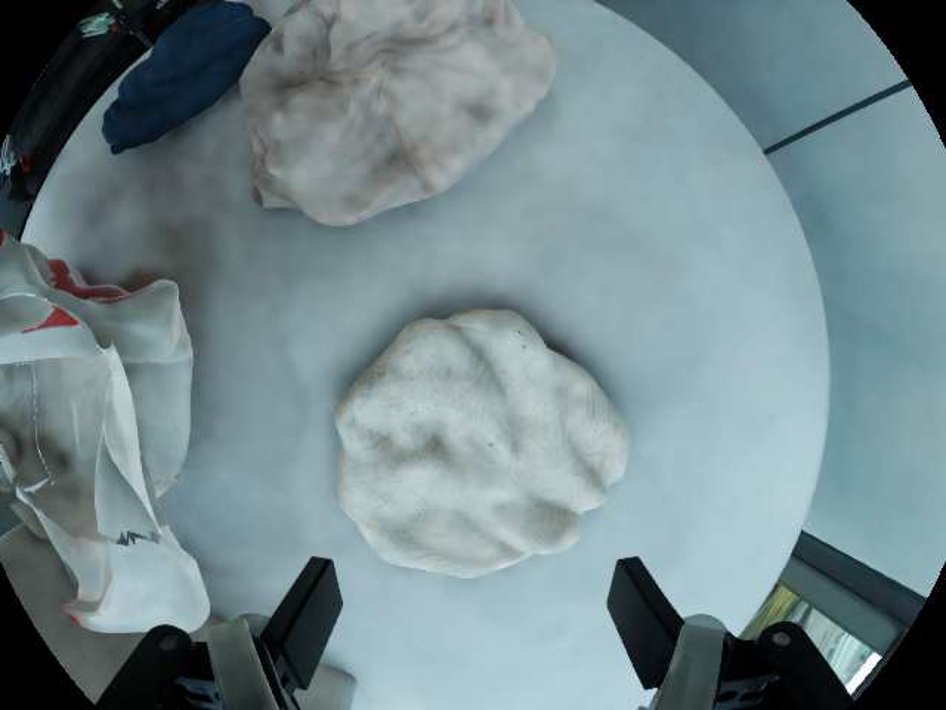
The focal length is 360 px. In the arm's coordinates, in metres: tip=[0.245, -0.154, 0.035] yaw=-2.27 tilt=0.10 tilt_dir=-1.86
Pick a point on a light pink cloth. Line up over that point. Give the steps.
Light pink cloth: pixel (411, 93)
Going straight down, the gripper lands at: (460, 480)
Offset right in the image ≈ -0.025 m
Offset up in the image ≈ 0.192 m
Image right, in the arm's axes = (cos(yaw), sin(yaw)) = (cos(-2.27), sin(-2.27)) = (-0.644, -0.765)
Image up, in the arm's axes = (-sin(yaw), cos(yaw)) = (0.765, -0.644)
Move = offset right * image right + offset up * image up = -0.025 * (-0.644, -0.765) + 0.192 * (0.765, -0.644) = (0.163, -0.105) m
New position = tip + move = (0.245, -0.154) + (0.163, -0.105) = (0.408, -0.259) m
Distance to move = sqrt(0.163^2 + (-0.105)^2) = 0.194 m
Lined up to begin with (within 0.02 m)? 0.194 >= 0.02, so no
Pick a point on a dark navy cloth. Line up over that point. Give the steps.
Dark navy cloth: pixel (170, 96)
Going straight down, the gripper lands at: (460, 480)
Offset right in the image ≈ -0.224 m
Offset up in the image ≈ 0.262 m
Image right, in the arm's axes = (cos(yaw), sin(yaw)) = (cos(-2.27), sin(-2.27)) = (-0.644, -0.765)
Image up, in the arm's axes = (-sin(yaw), cos(yaw)) = (0.765, -0.644)
Move = offset right * image right + offset up * image up = -0.224 * (-0.644, -0.765) + 0.262 * (0.765, -0.644) = (0.345, 0.003) m
New position = tip + move = (0.245, -0.154) + (0.345, 0.003) = (0.590, -0.151) m
Distance to move = sqrt(0.345^2 + 0.003^2) = 0.345 m
Lined up to begin with (within 0.02 m)? 0.345 >= 0.02, so no
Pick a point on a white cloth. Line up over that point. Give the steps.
White cloth: pixel (495, 413)
Going straight down, the gripper lands at: (460, 480)
Offset right in the image ≈ 0.018 m
Offset up in the image ≈ 0.036 m
Image right, in the arm's axes = (cos(yaw), sin(yaw)) = (cos(-2.27), sin(-2.27)) = (-0.644, -0.765)
Image up, in the arm's axes = (-sin(yaw), cos(yaw)) = (0.765, -0.644)
Move = offset right * image right + offset up * image up = 0.018 * (-0.644, -0.765) + 0.036 * (0.765, -0.644) = (0.016, -0.037) m
New position = tip + move = (0.245, -0.154) + (0.016, -0.037) = (0.261, -0.191) m
Distance to move = sqrt(0.016^2 + (-0.037)^2) = 0.040 m
Lined up to begin with (within 0.02 m)? 0.040 >= 0.02, so no
